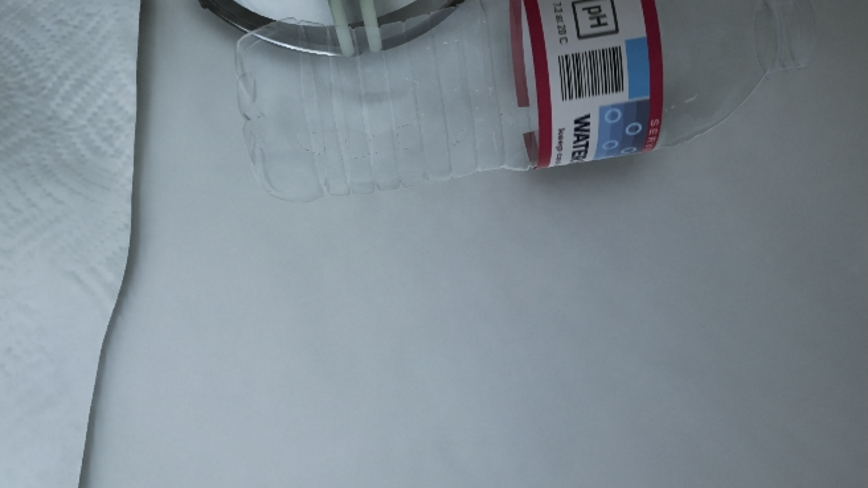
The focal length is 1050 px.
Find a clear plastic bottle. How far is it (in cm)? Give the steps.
Location: (691, 54)
Edge pixels: (241, 115), (810, 62)
Apparent size = sqrt((810 - 241)^2 + (115 - 62)^2) = 571 px
True size ≈ 19.3 cm
Depth = focal length * true size / apparent size = 1050 * 19.3 / 571 = 35.5 cm
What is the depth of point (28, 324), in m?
0.387
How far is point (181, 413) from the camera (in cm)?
37.9
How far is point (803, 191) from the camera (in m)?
0.377
